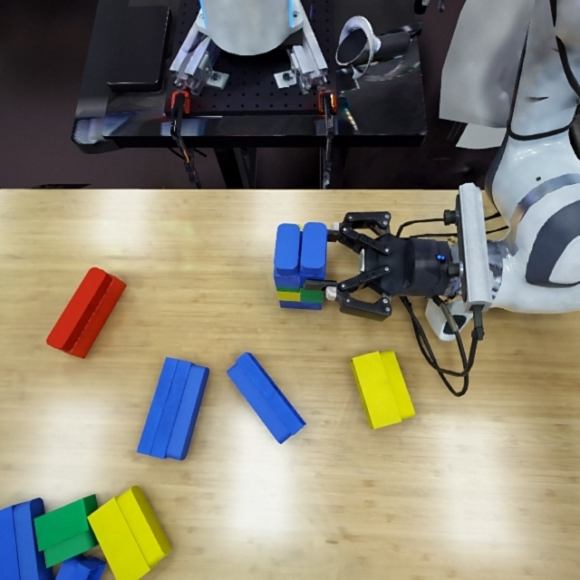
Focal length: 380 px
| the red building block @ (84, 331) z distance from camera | 21.5 inches. |
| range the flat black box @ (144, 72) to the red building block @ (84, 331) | 18.7 inches. |
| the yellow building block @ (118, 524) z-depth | 18.4 inches. |
